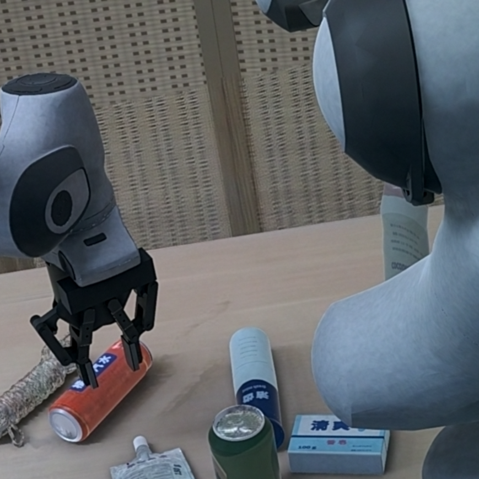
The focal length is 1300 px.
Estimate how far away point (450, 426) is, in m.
1.04
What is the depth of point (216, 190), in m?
2.62
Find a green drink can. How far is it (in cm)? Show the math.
Location: (233, 433)
Edges: (214, 470), (278, 459)
Size in pixels = √((278 − 214)² + (470 − 459)²) = 65 px
True size ≈ 6.4 cm
Distance from the camera = focal length × true size / size in pixels = 1300 × 6.4 / 65 = 128.0 cm
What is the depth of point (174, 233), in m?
2.67
